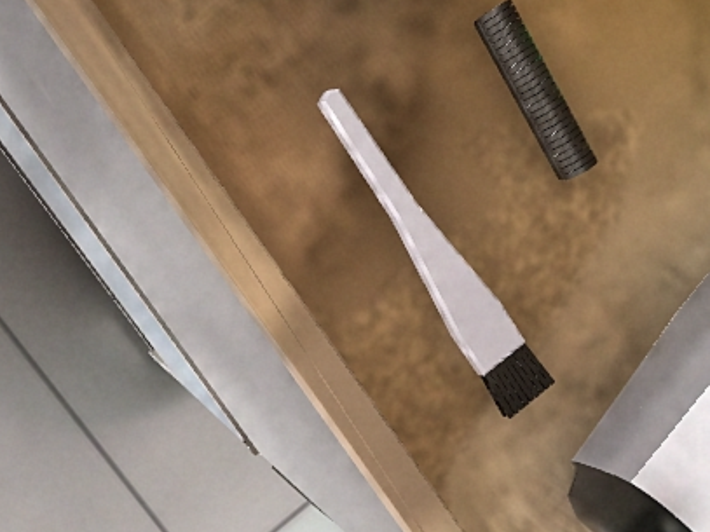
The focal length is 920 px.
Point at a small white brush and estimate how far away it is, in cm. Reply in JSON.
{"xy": [487, 349], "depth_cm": 18.1}
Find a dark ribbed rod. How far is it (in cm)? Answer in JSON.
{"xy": [518, 60], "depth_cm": 17.6}
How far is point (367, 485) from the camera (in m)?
0.203
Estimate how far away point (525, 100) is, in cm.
17.9
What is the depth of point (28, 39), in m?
0.216
